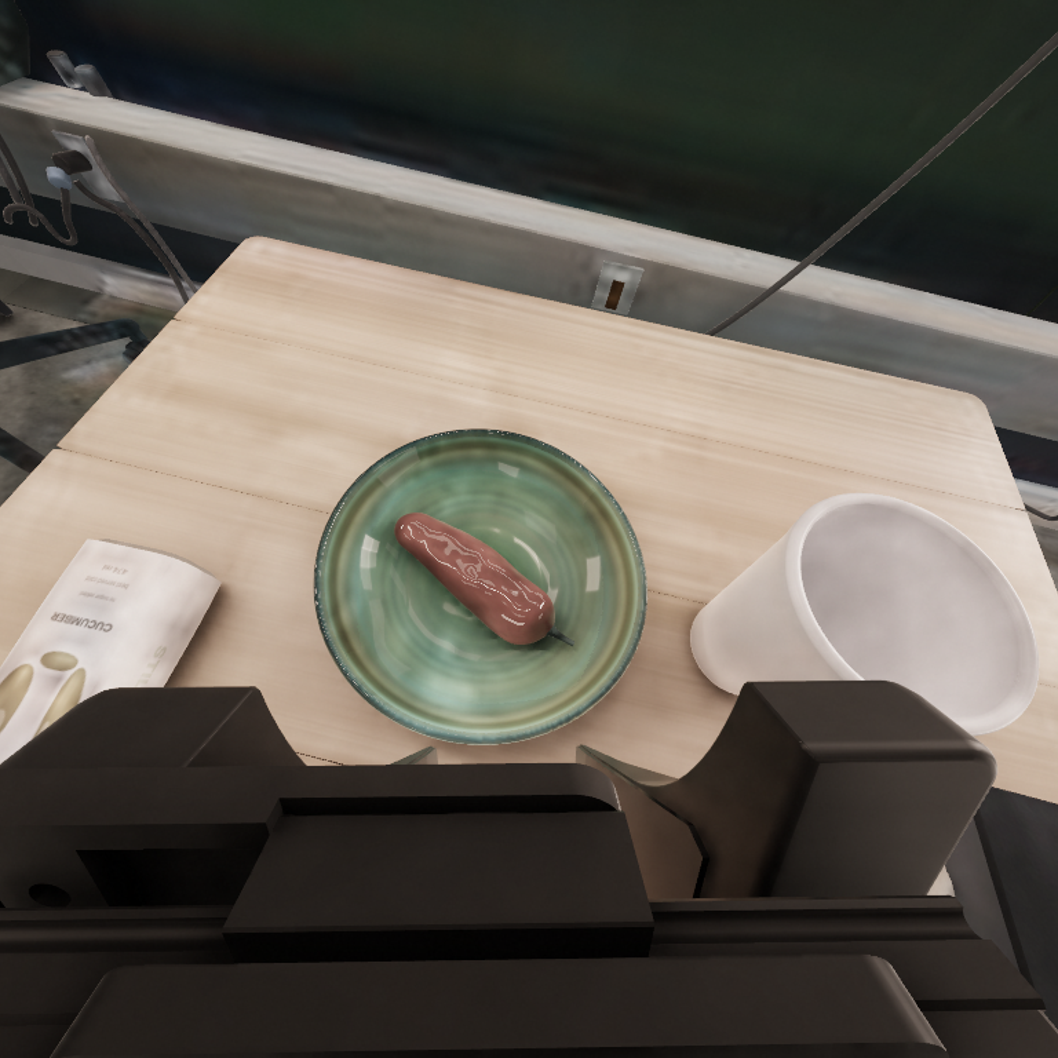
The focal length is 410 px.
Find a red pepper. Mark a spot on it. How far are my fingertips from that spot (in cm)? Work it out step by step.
Where the fingertips would meet: pixel (506, 757), depth ≈ 14.5 cm
Red pepper: pixel (482, 594), depth ≈ 25.1 cm
Ahead = object depth - fingertip depth = 25.1 - 14.5 = 10.6 cm
Right of the fingertips ≈ -1.6 cm
Down from the fingertips ≈ -4.1 cm
Total distance = √(ahead² + right² + down²) = √(10.6² + (-1.6)² + (-4.1)²) = 11.5 cm
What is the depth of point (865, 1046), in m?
0.022
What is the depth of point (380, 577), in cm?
27.3
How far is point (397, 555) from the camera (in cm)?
28.4
